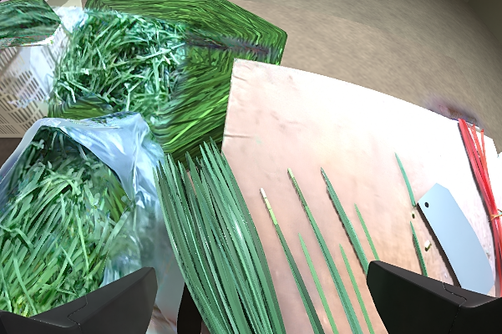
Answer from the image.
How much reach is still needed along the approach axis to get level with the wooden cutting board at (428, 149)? approximately 12.4 in
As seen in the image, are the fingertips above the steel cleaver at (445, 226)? no
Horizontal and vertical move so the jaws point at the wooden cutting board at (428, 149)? 12.3 in to the right and 1.6 in up
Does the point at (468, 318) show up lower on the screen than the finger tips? yes
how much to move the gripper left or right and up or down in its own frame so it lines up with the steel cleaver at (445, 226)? 11.8 in to the right and 2.6 in down
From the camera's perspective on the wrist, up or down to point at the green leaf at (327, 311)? down
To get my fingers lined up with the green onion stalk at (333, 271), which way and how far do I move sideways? 3.9 in to the right
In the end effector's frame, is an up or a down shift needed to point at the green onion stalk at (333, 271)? down
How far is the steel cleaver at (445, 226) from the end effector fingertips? approximately 15.0 in
